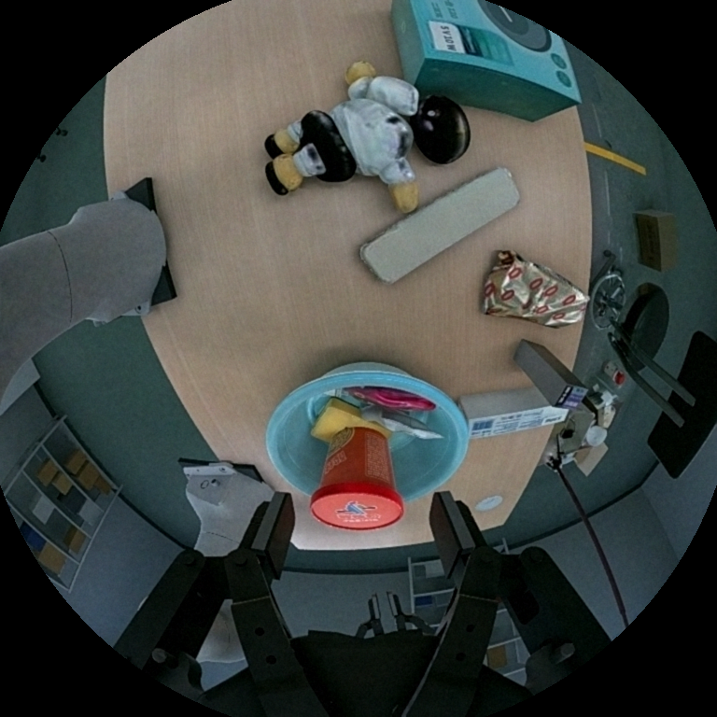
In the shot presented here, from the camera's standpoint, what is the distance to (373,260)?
9.71 inches

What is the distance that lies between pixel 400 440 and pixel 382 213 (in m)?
0.319

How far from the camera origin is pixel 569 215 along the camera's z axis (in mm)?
216

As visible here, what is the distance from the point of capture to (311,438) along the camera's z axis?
371mm

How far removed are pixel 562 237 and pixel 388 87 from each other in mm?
261

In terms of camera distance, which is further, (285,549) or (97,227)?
(97,227)

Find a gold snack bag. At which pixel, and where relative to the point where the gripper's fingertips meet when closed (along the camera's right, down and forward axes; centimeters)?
[527,296], offset (19.2, -14.1, 14.2)

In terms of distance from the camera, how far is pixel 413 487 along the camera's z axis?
1.113 ft

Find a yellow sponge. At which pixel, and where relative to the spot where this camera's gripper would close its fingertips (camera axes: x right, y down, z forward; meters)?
[326,421], offset (-0.045, 0.015, 0.235)

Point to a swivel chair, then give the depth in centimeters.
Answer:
(638, 325), 43.4 centimeters

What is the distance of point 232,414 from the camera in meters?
0.384

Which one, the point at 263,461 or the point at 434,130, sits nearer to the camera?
the point at 434,130

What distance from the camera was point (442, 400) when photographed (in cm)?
24.2

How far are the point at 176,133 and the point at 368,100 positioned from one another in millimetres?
237

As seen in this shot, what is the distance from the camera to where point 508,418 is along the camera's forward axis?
0.311 m

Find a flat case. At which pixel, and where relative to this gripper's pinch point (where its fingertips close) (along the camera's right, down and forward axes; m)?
(393, 261), offset (0.033, -0.166, 0.138)

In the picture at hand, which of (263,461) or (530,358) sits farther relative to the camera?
(263,461)

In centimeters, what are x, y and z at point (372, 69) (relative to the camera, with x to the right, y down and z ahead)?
(1.3, -26.3, 13.3)

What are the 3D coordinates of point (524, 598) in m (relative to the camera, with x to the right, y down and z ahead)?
(0.062, 0.089, 0.053)

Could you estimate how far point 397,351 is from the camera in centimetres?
32.0

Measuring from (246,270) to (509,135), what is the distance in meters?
0.341
